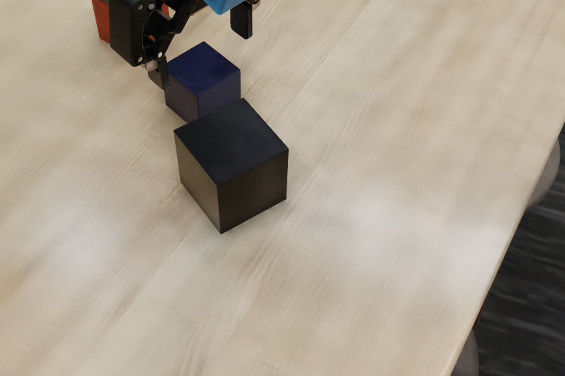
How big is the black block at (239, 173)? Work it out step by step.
Actual size ≈ 9.2 cm
Edges: (207, 114), (260, 212)
Size in pixels = sqrt((260 - 207)^2 + (212 - 114)^2) = 111 px
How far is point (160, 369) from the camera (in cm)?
54.0
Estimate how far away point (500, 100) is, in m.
0.733
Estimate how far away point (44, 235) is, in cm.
59.8
